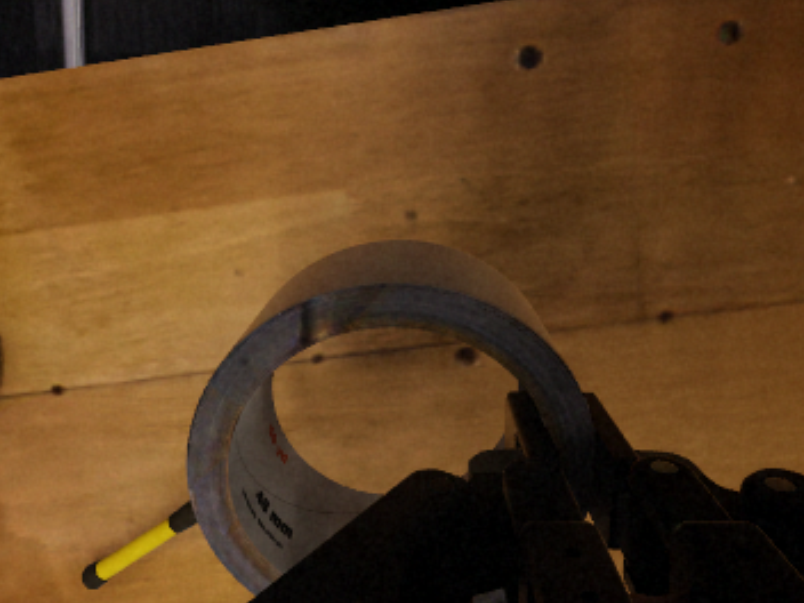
the small yellow screwdriver at (117,560) separation from fingertips: 24 centimeters
